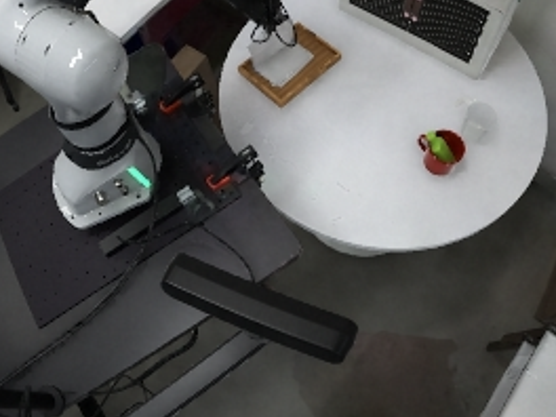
Relative to pixel column 253, row 350, the red mug located at column 458, row 152 is further back by 0.6 metres.
Relative to pixel column 319, row 199, pixel column 335, row 20 is further back by 0.2 metres.
Relative to pixel column 194, row 388, pixel column 342, row 11 is further back by 0.9 metres.
The estimated depth of pixel column 508, row 260 from the camera is 1.7 metres.
From where the picture was taken, pixel column 485, row 287 is about 1.7 metres away.
The real-world distance between the red mug located at column 458, row 152 and pixel column 253, row 350 is approximately 0.8 metres.
The Euclidean distance from pixel column 194, row 388 to pixel column 342, row 11 measures 1.2 metres.
